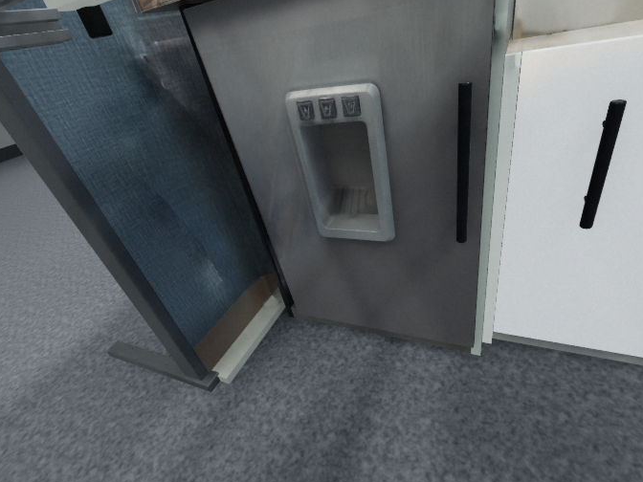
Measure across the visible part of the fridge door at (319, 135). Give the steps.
True size ≈ 32.2 cm
Edge pixels: (228, 130), (485, 146)
Size in the image = √((485 − 228)² + (146 − 130)²) = 257 px
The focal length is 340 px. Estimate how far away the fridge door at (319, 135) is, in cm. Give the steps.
Depth = focal length × true size / size in the image = 340 × 32.2 / 257 = 42.6 cm
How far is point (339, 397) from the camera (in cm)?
52.4
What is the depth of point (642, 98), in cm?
30.5
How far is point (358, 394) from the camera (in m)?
0.522
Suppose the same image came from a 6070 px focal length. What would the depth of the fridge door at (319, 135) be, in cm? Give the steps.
Depth = focal length × true size / size in the image = 6070 × 32.2 / 257 = 760.5 cm
